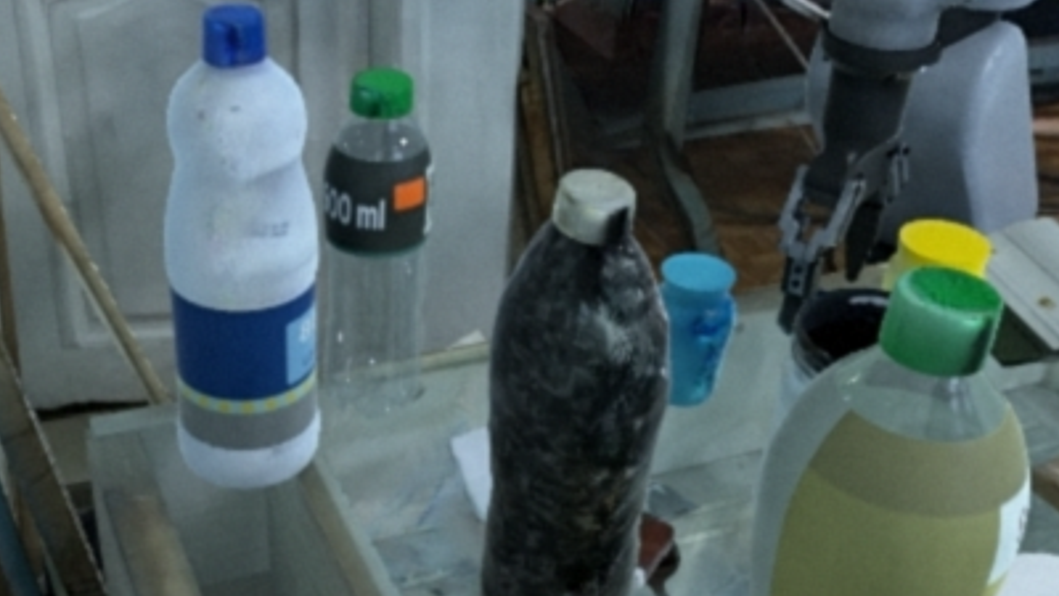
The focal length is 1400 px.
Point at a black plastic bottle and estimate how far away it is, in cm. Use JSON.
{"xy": [607, 329], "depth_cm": 53.0}
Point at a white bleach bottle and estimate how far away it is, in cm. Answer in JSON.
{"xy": [255, 152], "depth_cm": 67.8}
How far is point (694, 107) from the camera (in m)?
2.60
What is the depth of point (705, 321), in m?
0.83
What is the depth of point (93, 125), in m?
1.75
